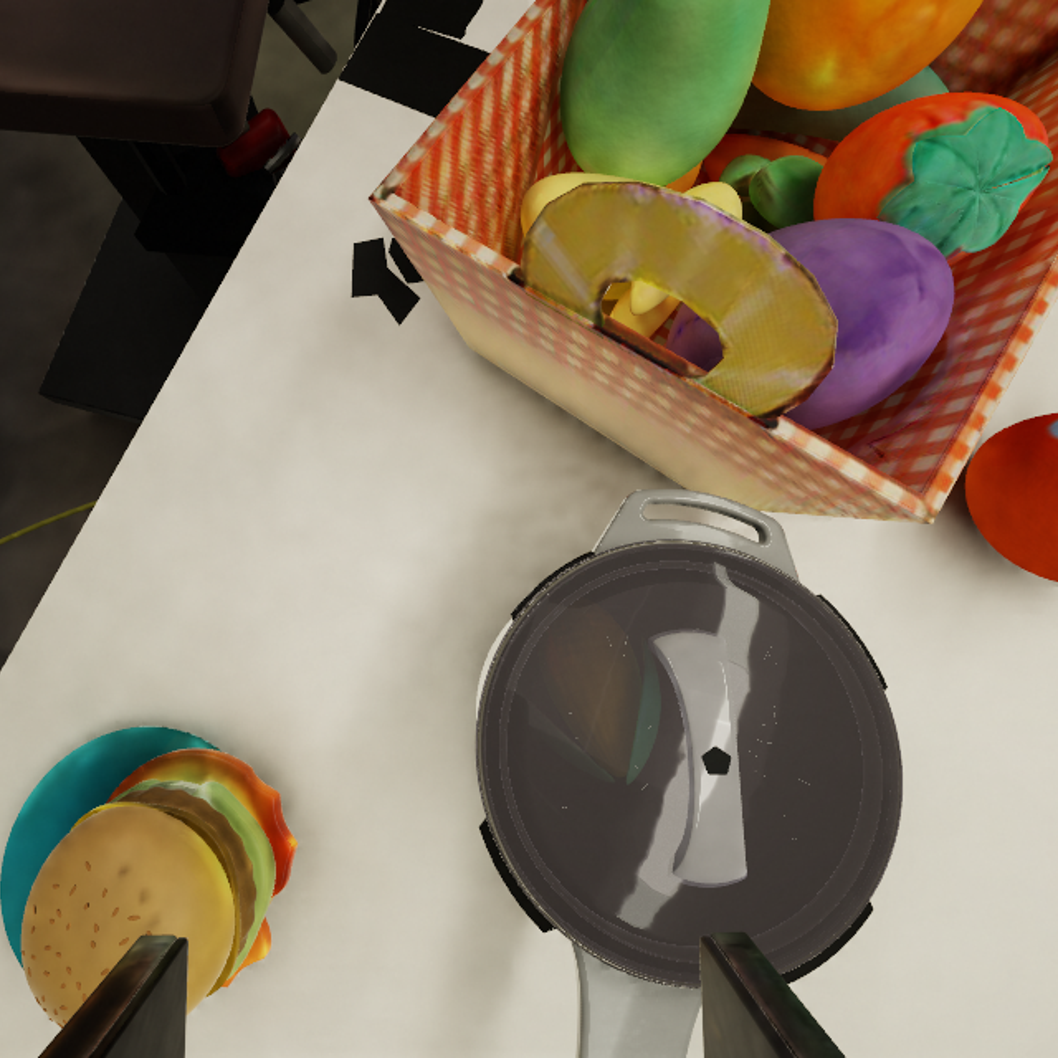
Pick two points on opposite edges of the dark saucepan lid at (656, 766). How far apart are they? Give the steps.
Real size ≈ 10.8 cm
Opposite edges: (481, 798), (895, 724)
Size in the image = √((895 - 481)² + (798 - 724)²) = 421 px
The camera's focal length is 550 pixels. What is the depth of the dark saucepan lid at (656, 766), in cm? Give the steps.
Distance from the camera = focal length · real size / size in the image = 550 · 10.8 / 421 = 14.1 cm
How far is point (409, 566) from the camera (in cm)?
24.0
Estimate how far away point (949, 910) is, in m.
0.21
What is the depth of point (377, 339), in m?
0.26
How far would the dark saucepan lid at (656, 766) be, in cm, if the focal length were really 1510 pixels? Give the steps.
Distance from the camera = focal length · real size / size in the image = 1510 · 10.8 / 421 = 38.7 cm
